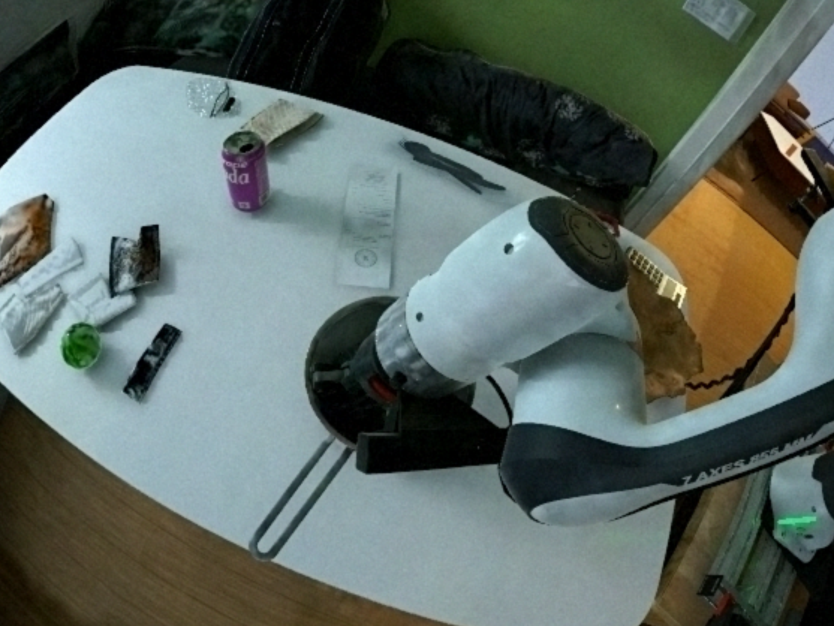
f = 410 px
- Test: the white paper located at x=358, y=259 width greater than 6 in? Yes or no?
- no
- distance the white paper located at x=358, y=259 and the dark floral cushion located at x=427, y=75
I need it in inches.
- 28.4 in
- So how far is the purple soda can located at x=249, y=183 from the saucepan located at x=352, y=328, in inches?
- 10.9 in
